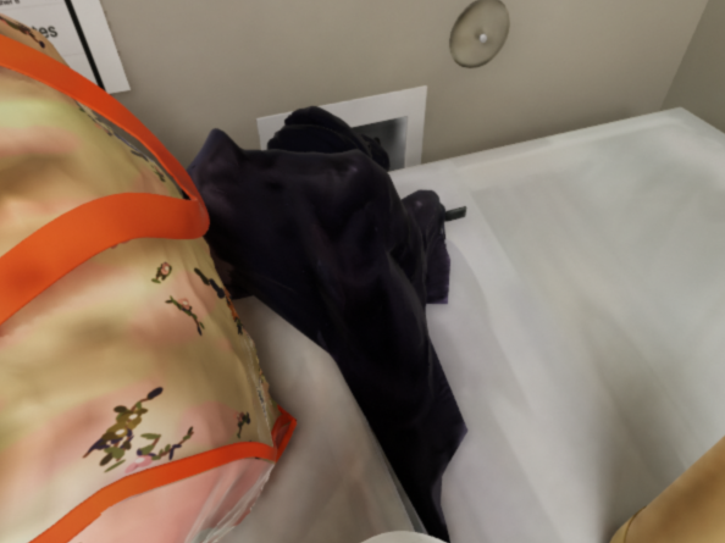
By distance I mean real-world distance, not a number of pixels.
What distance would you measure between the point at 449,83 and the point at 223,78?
1.185 feet

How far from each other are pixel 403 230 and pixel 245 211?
0.510ft

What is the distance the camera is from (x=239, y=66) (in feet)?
2.295

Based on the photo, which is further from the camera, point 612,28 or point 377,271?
point 612,28

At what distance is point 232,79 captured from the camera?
70.7 cm

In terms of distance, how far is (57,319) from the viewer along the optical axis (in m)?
0.289

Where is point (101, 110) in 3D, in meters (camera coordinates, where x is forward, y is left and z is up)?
(0.363, 0.181, 0.112)

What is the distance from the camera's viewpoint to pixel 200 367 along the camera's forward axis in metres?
0.314

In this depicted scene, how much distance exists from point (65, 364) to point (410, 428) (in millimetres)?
284

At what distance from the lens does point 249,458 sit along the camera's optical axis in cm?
31.2

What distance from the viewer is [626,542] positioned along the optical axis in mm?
346

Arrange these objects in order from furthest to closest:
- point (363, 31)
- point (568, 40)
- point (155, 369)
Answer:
point (568, 40) > point (363, 31) > point (155, 369)

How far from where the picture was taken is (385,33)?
74.6 centimetres

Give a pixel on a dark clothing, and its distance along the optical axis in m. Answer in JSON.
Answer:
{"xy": [317, 249], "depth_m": 0.453}

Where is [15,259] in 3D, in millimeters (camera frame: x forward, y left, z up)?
(261, 175, 6)

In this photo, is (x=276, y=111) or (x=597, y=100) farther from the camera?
(x=597, y=100)

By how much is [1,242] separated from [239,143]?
0.502 meters

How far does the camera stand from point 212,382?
0.316 metres
